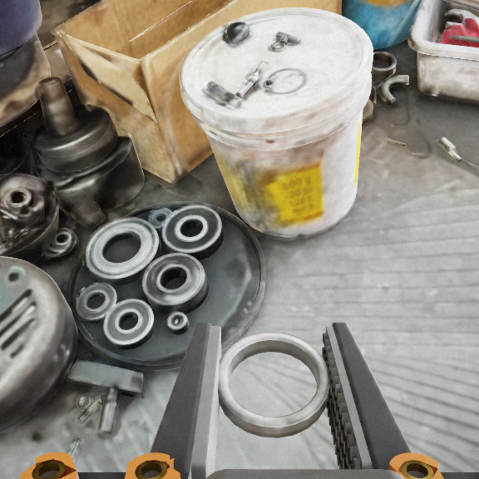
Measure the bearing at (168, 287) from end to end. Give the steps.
Physical size ≈ 3.8 cm
Edges: (147, 298), (203, 270)
Size in the image = √((203 − 147)² + (298 − 270)²) = 63 px
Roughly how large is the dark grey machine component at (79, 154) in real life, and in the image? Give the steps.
Physical size ≈ 8.2 cm
Edges: (42, 111), (123, 203)
Size in the image = √((123 − 42)² + (203 − 111)²) = 123 px
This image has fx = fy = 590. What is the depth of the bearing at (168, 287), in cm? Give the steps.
Depth = focal length × physical size ÷ size in the image = 590 × 3.8 ÷ 63 = 35.6 cm
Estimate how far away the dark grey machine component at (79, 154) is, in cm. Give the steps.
Depth = focal length × physical size ÷ size in the image = 590 × 8.2 ÷ 123 = 39.3 cm
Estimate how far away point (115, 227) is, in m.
0.397
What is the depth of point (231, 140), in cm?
32.8
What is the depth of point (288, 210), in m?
0.375
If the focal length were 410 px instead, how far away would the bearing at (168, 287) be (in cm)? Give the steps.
Depth = focal length × physical size ÷ size in the image = 410 × 3.8 ÷ 63 = 24.7 cm
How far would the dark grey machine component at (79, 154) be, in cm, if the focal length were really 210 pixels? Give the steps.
Depth = focal length × physical size ÷ size in the image = 210 × 8.2 ÷ 123 = 14.0 cm
